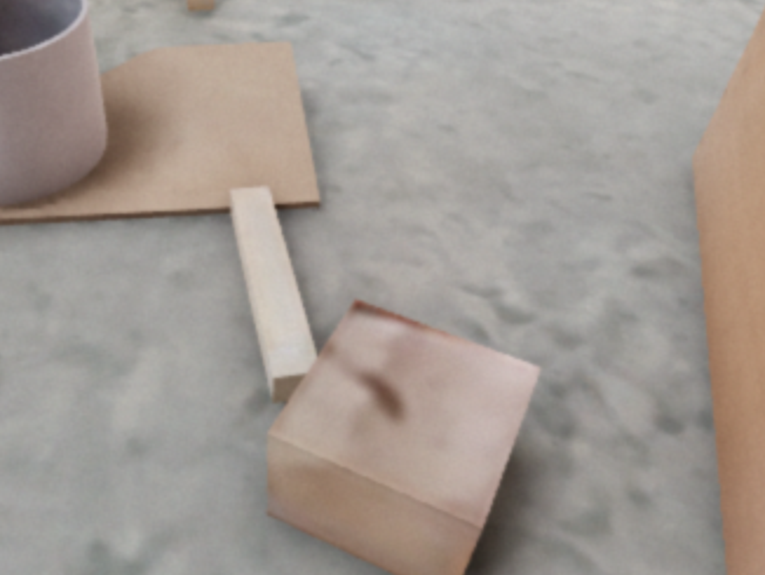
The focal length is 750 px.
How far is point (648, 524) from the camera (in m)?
0.201
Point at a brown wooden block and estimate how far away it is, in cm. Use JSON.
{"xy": [367, 456], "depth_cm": 16.8}
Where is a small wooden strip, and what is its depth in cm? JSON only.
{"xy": [259, 238], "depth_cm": 25.6}
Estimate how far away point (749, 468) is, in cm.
19.4
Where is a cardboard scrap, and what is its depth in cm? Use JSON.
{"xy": [219, 118], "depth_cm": 30.6}
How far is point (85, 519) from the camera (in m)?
0.194
